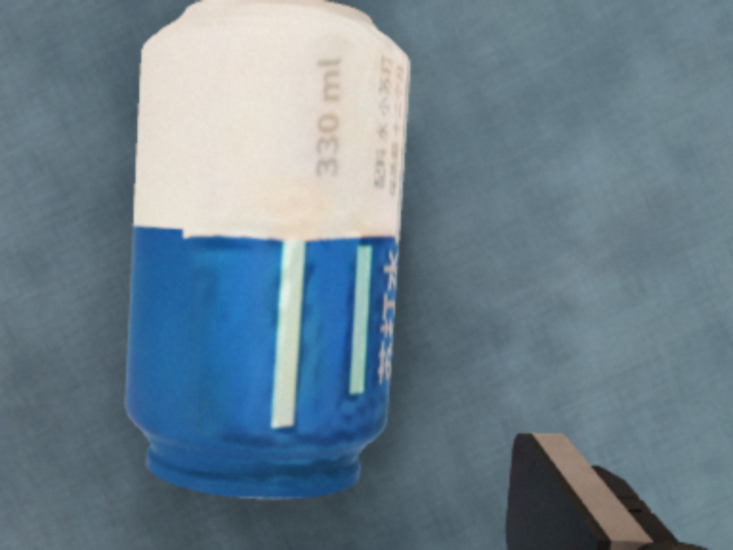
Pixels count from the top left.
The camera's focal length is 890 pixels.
Input: Should the gripper go up or down in the onboard camera view so it's aimed squarely at point (609, 193)? Answer in a sentence.
Output: In the camera picture, the jaws need to travel toward point (609, 193) by going up.
Input: How far would the fingers have to move in a straight line to touch point (361, 516)? Tell me briefly.
Output: The distance from the fingertips to point (361, 516) is 120 millimeters.
Input: What is the current distance between the fingertips and point (550, 172)? Answer in a sentence.
Output: Distance from the claw tips to point (550, 172) is estimated at 147 millimeters.
Input: What lateral offset do the fingertips have to make up to be aligned with point (609, 193)? Answer in a sentence.
Output: The sideways correction needed to align the end effector with point (609, 193) is 100 millimeters to the right.
Input: Along the approach direction, how far is point (609, 193) past the fingertips? Answer in a sentence.
Output: Projected onto the approach axis, the distance from the fingertips to point (609, 193) comes to 114 millimeters.
